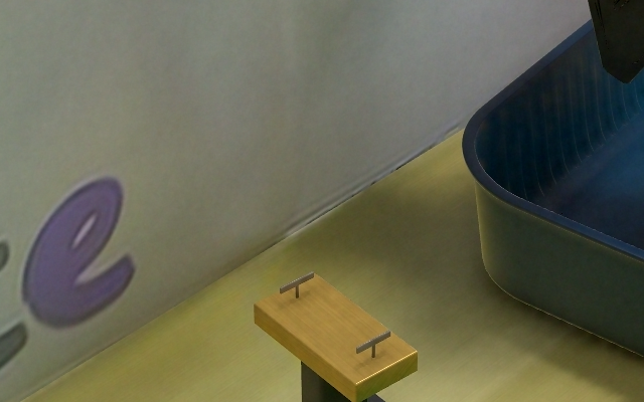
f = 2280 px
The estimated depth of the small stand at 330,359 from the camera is eight hundred sixteen millimetres.
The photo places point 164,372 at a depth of nine hundred nine millimetres.
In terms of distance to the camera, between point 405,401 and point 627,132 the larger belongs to point 627,132.
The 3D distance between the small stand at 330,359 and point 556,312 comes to one hundred forty-six millimetres.
